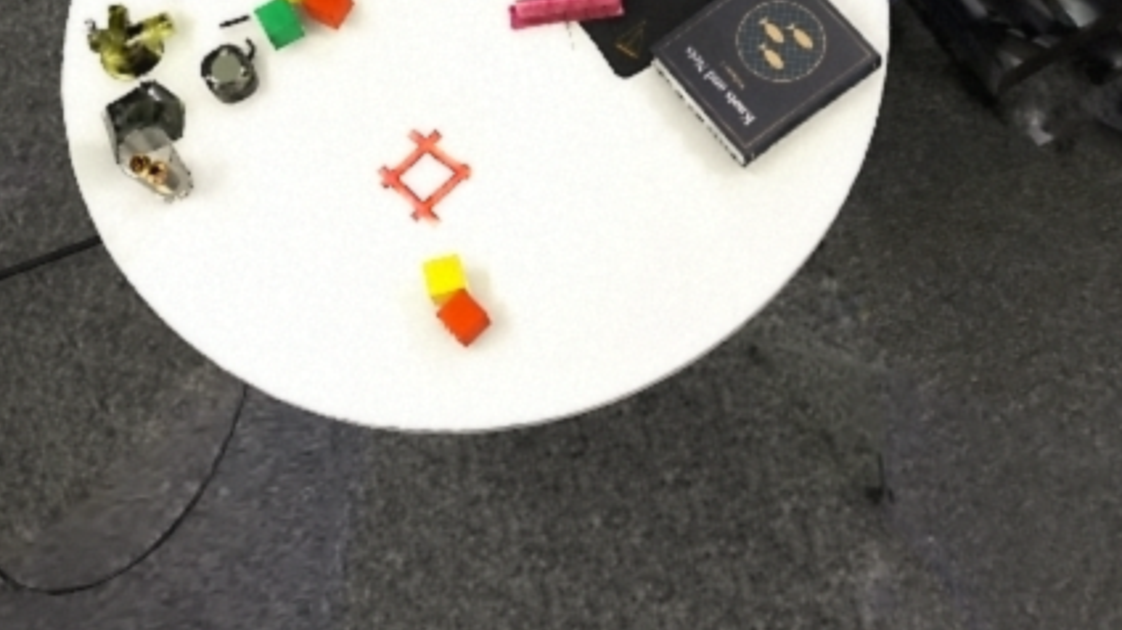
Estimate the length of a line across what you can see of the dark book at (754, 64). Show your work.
True size ~ 24.2 cm
Edge pixels: (693, 111), (834, 5)
Size in pixels = sqrt((834 - 693)**2 + (111 - 5)**2) = 176 px
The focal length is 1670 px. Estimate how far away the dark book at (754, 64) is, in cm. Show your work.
Distance = focal length * true size / size in pixels = 1670 * 24.2 / 176 = 229.6 cm
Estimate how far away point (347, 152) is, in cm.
235.1
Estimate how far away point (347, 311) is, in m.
2.269
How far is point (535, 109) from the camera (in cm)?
234.2
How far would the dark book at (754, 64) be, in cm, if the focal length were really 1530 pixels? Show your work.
Distance = focal length * true size / size in pixels = 1530 * 24.2 / 176 = 210.4 cm
